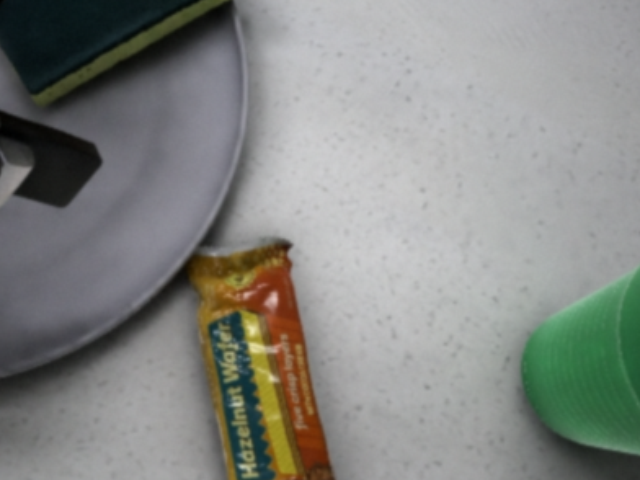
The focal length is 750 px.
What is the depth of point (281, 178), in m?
0.340
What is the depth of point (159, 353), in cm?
31.3
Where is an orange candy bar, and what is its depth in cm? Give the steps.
Position in the image: (271, 430)
Edge pixels: (212, 400), (311, 382)
Apparent span = √((311 - 212)² + (400 - 382)²) = 101 px
Actual span ≈ 3.9 cm
Depth = focal length × actual span / apparent span = 750 × 3.9 / 101 = 29.0 cm
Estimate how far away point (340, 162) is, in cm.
34.6
